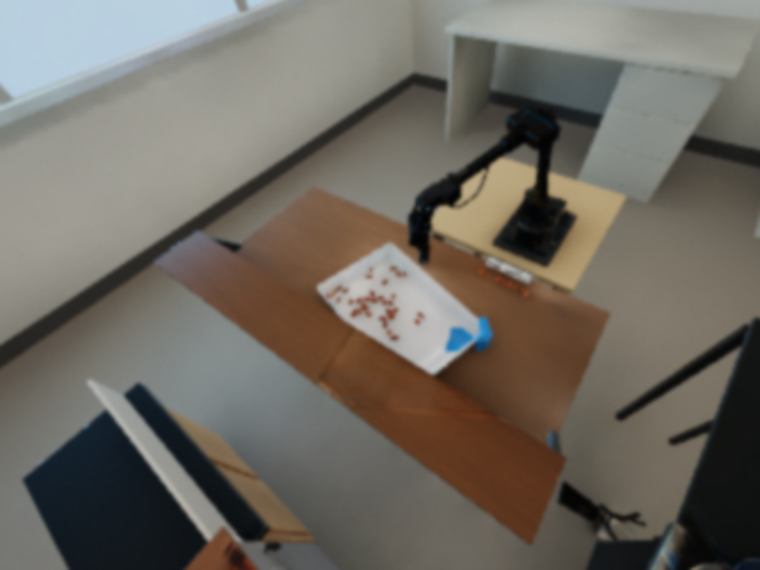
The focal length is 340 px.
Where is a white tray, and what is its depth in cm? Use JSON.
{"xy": [427, 343], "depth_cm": 79.4}
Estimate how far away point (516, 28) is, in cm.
197.0
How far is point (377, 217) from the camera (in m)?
1.073
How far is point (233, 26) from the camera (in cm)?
181.2
